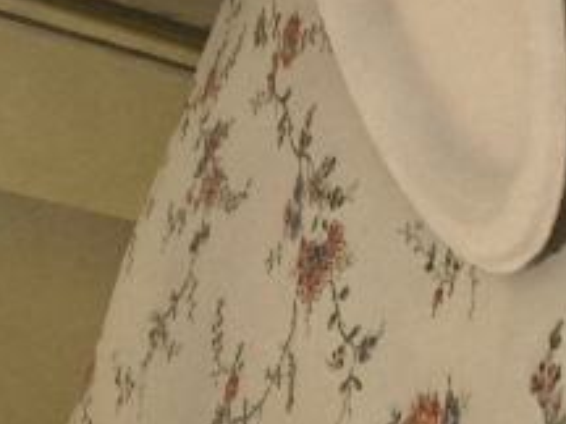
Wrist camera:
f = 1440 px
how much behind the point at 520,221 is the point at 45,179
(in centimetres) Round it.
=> ~58 centimeters.
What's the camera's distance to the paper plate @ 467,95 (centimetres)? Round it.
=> ~49 centimeters.
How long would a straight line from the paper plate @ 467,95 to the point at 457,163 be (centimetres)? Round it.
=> ~3 centimeters.
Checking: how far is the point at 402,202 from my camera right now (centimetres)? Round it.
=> ~56 centimeters.
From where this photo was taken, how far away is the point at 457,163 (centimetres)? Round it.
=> ~51 centimeters.
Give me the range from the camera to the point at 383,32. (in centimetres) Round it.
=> ~56 centimeters.
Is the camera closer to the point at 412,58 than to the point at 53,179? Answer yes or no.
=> Yes.
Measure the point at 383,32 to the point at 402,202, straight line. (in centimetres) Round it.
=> ~7 centimeters.
